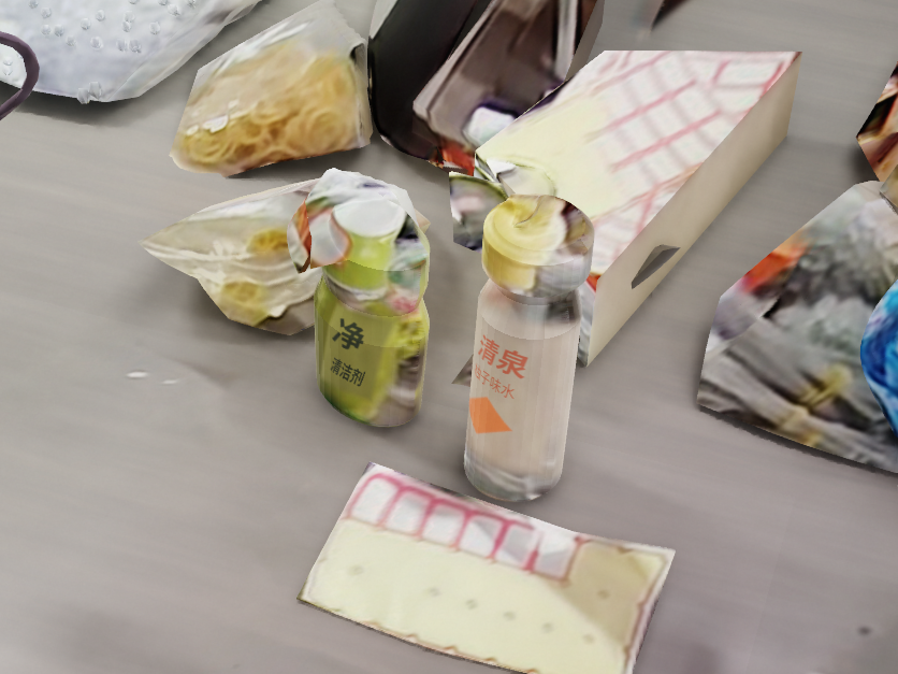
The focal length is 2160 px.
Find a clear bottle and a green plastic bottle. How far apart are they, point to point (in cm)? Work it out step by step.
Clear bottle: pixel (517, 407), depth ≈ 129.8 cm
Green plastic bottle: pixel (378, 292), depth ≈ 132.7 cm
Difference in the image plane ≈ 10.8 cm
Depth difference = 132.7 - 129.8 = 2.9 cm
Straight-line distance = √(difference in the image plane² + depth difference²) = √(10.8² + 2.9²) = 11.2 cm
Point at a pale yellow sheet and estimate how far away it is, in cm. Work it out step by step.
Location: (399, 570)
Opposite edges: (329, 535), (648, 627)
Span in the image = √((648 - 329)² + (627 - 535)²) = 332 px
Actual span ≈ 20.0 cm
Depth = focal length × actual span / span in the image = 2160 × 20.0 / 332 = 130.1 cm
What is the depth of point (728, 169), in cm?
155.0
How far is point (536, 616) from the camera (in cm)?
127.5
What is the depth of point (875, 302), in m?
1.435
